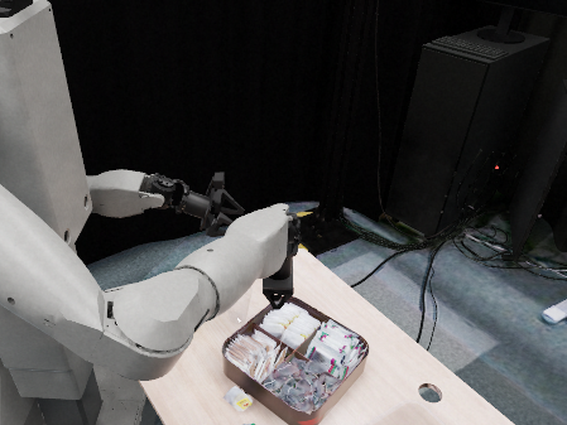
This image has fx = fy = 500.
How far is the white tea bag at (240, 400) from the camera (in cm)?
103.7
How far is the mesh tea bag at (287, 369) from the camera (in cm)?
106.2
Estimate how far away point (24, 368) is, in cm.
115.3
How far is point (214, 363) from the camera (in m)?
1.131
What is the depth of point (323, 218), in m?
2.624
